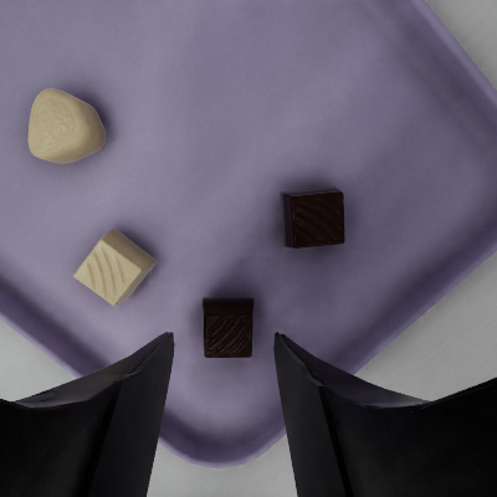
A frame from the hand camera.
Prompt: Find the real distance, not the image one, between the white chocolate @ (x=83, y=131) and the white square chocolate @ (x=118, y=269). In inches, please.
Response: 2.3 inches.

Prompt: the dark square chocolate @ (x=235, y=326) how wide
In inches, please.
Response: 0.9 inches.

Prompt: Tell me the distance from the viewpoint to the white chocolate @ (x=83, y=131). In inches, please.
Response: 4.6 inches.

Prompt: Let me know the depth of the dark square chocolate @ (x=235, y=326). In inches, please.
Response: 5.3 inches.

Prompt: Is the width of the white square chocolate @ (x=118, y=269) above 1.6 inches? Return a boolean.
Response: False

